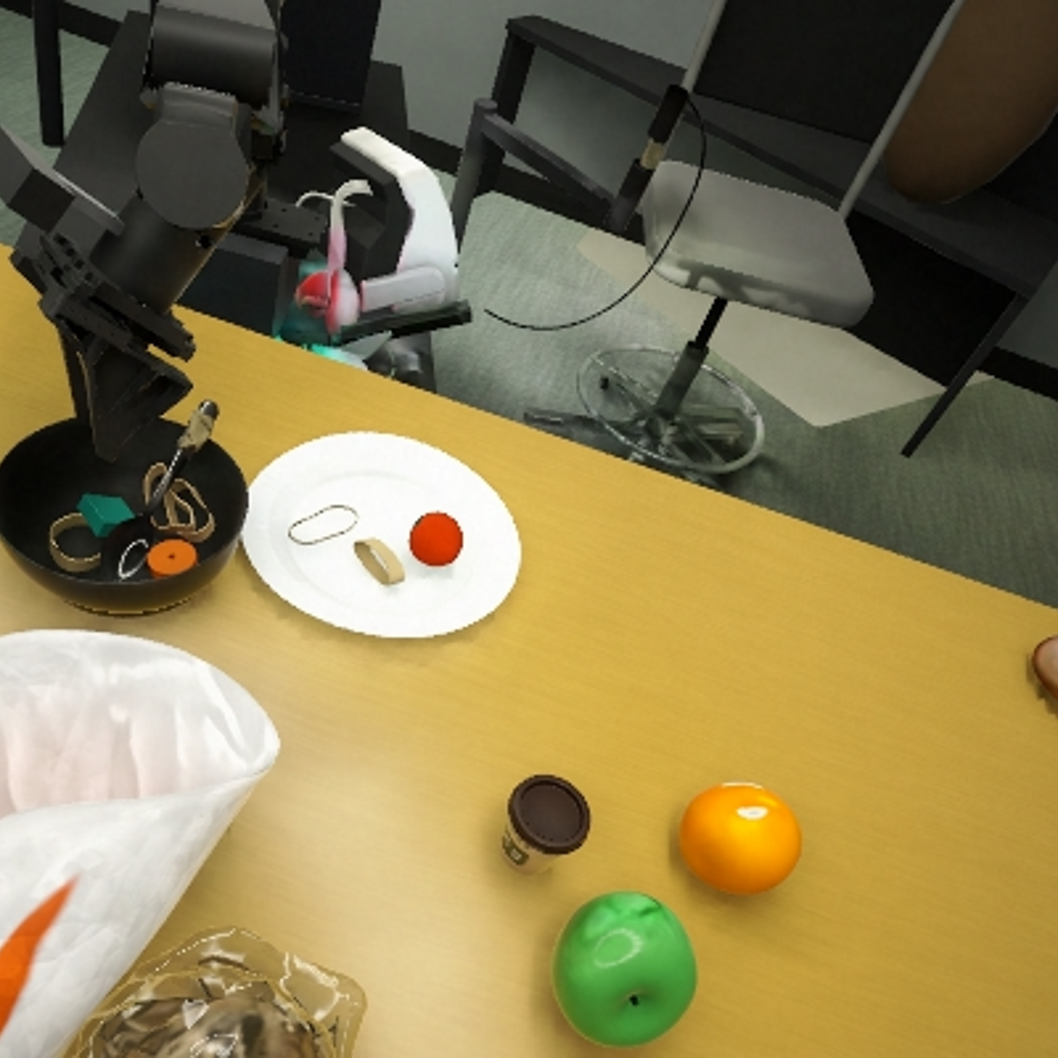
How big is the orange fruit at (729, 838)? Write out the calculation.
Actual span: about 7.5 cm
Edge pixels: (680, 838), (801, 838)
Apparent span = 801 - 680 = 121 px
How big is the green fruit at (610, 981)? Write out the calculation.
Actual span: about 8.2 cm
Edge pixels: (570, 1023), (676, 916)
Apparent span = sqrt((676 - 570)^2 + (1023 - 916)^2) = 151 px
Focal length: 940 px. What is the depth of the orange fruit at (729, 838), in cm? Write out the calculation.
Depth = focal length * actual span / apparent span = 940 * 7.5 / 121 = 58.3 cm
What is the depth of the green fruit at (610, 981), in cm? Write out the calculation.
Depth = focal length * actual span / apparent span = 940 * 8.2 / 151 = 51.0 cm
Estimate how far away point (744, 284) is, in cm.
174.6
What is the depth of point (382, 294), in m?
1.151
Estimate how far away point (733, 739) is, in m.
0.715
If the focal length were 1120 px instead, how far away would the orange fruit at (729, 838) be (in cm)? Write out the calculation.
Depth = focal length * actual span / apparent span = 1120 * 7.5 / 121 = 69.4 cm
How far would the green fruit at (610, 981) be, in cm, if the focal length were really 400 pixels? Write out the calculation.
Depth = focal length * actual span / apparent span = 400 * 8.2 / 151 = 21.7 cm
